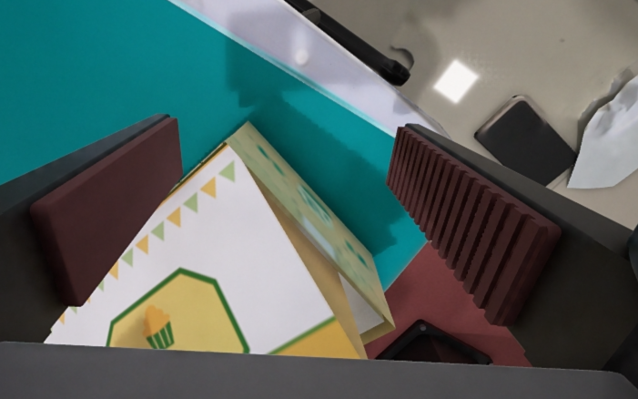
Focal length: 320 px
What depth would a depth sensor at the camera report for the white wrapper seen at (618, 148)? 549mm
What depth would a depth sensor at the camera report for the spot at pixel (270, 249)? 113mm
What depth would a depth sensor at the camera report for the phone seen at (505, 138)? 557mm
What depth would a depth sensor at the camera report for the spot at pixel (517, 50)? 517mm
